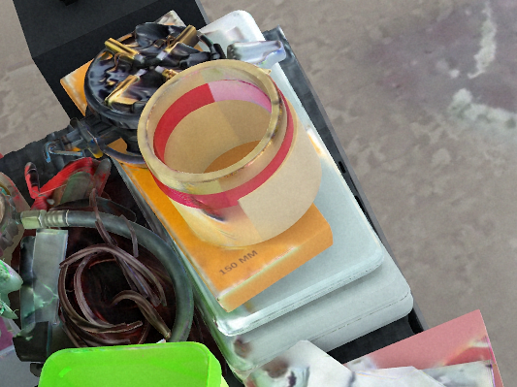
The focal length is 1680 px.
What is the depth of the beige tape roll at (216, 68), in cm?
101.2
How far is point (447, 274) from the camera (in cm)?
196.2
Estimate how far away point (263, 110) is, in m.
1.07
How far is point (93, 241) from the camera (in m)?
1.19
